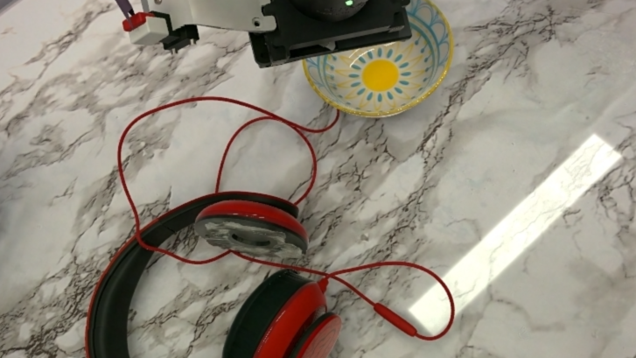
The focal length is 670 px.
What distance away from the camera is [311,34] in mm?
395

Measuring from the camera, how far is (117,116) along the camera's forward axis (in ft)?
2.022

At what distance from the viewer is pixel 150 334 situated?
0.534 meters

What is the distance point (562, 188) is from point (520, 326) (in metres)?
0.117

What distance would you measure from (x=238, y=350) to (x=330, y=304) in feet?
0.340

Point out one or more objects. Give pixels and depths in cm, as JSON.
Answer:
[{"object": "red headphones", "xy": [270, 315], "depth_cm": 43.6}, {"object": "red headphone cable", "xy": [387, 312], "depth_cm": 50.6}]

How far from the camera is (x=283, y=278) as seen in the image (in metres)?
0.461

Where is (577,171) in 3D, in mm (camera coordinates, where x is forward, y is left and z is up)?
(538, -209, 6)

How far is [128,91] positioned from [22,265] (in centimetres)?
18.3

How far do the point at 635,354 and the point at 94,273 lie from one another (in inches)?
16.83

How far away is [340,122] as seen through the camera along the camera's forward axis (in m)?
0.583

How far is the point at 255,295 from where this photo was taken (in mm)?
444

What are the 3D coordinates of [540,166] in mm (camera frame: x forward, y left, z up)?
(543, -181, 10)

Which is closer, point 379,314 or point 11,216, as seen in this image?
point 379,314

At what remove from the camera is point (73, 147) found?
0.610 metres

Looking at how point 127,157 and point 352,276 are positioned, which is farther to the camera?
point 127,157

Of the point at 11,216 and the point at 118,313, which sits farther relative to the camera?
the point at 11,216

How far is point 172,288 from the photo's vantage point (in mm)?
546
